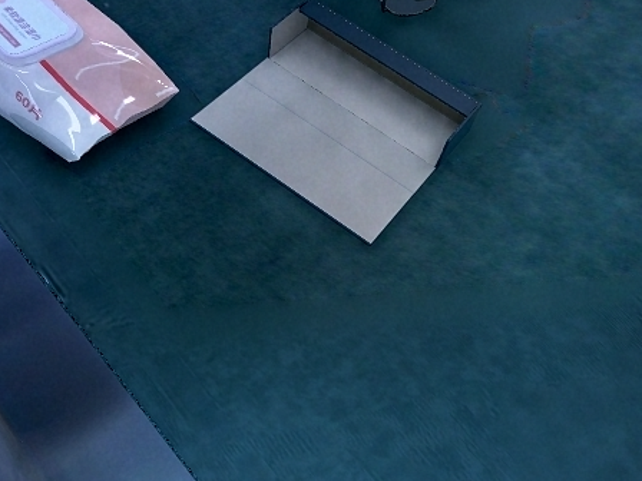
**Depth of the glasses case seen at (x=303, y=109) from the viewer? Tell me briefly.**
486 mm, roughly.

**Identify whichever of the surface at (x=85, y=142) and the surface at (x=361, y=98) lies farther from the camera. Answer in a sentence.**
The surface at (x=361, y=98) is deeper.

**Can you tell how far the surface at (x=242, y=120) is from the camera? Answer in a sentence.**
The surface at (x=242, y=120) sits about 473 mm away.

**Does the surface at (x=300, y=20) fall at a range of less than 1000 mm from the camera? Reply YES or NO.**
YES

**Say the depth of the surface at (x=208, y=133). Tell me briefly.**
About 463 mm.

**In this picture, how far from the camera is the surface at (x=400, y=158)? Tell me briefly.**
Approximately 475 mm.

